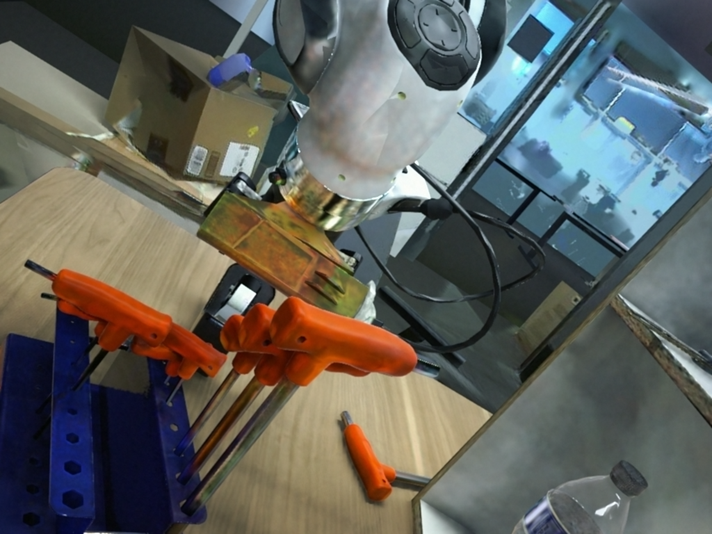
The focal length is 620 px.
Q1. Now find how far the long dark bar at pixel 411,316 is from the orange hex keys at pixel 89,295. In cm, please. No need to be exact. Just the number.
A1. 98

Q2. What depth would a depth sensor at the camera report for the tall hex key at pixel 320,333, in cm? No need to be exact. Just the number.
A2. 31

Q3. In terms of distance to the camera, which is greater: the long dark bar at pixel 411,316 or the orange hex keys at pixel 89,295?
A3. long dark bar

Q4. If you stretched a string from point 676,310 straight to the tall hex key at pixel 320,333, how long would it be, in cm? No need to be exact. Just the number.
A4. 41

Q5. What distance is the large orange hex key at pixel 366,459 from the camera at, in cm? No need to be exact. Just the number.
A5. 65

